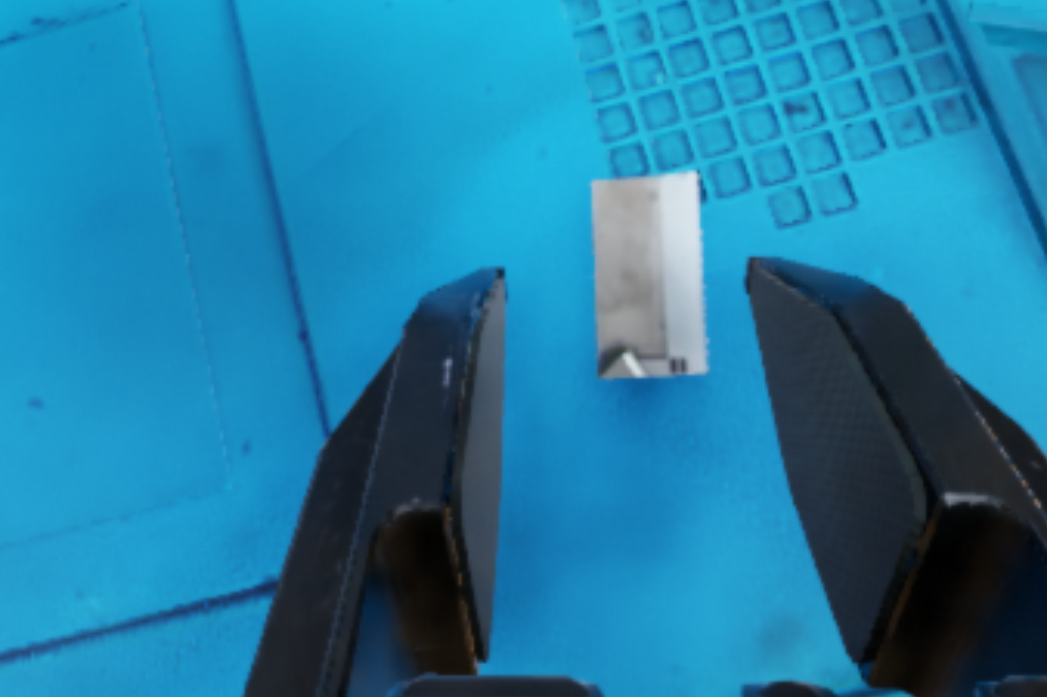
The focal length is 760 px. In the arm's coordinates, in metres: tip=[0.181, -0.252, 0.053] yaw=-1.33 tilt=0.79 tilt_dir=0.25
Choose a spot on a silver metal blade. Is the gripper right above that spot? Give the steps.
Silver metal blade: at (661, 209)
Spot straight below the gripper: (616, 298)
Gap right in the picture: about 0.009 m
Gap up in the picture: about 0.015 m
Picture right, in the arm's axes = (cos(yaw), sin(yaw)) = (cos(-1.33), sin(-1.33)) = (0.238, -0.971)
Picture up, in the arm's axes = (-sin(yaw), cos(yaw)) = (0.971, 0.238)
Move = gap right * picture right + gap up * picture up = 0.009 * (0.238, -0.971) + 0.015 * (0.971, 0.238) = (0.017, -0.005) m
Target = tip + move = (0.181, -0.252) + (0.017, -0.005) = (0.198, -0.257) m
Length of the move = sqrt(0.017^2 + (-0.005)^2) = 0.018 m
Lined up (within 0.02 m)? 0.018 < 0.02, so yes
